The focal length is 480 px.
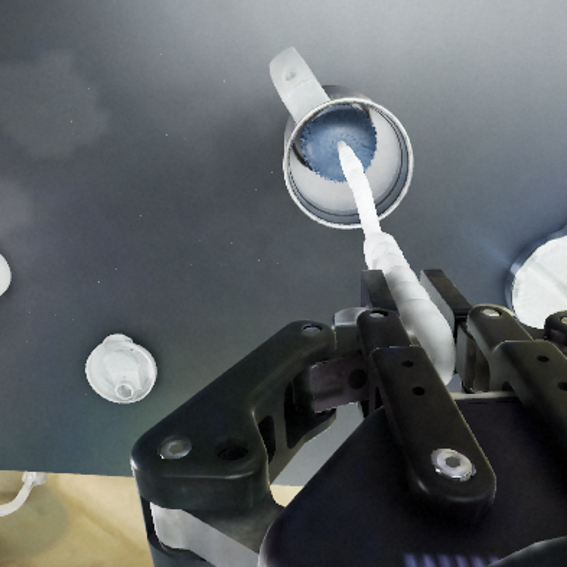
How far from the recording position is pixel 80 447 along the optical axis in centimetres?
69.5

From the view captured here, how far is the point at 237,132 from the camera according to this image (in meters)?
0.516

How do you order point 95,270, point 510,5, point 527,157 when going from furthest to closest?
1. point 95,270
2. point 527,157
3. point 510,5

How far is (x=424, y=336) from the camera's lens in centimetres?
12.6

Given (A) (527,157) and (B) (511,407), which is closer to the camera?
(B) (511,407)

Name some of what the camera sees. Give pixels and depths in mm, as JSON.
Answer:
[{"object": "plastic lid", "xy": [116, 357], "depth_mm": 621}]

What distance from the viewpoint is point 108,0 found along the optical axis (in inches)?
18.61

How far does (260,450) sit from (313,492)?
1.2 cm

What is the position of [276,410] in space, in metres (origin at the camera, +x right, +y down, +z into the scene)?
(-0.001, 0.028, 0.106)

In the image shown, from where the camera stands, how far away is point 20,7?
0.479 meters

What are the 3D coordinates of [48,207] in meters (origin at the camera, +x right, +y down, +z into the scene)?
(-0.268, -0.088, 0.559)

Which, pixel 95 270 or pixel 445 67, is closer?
pixel 445 67

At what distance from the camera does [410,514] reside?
0.071 metres

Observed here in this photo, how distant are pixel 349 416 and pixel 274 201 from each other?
0.316 metres

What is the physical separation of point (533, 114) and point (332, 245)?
260mm

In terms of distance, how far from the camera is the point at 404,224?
1.800 feet

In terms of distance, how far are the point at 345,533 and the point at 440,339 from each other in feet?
0.218

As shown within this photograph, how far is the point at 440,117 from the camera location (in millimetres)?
501
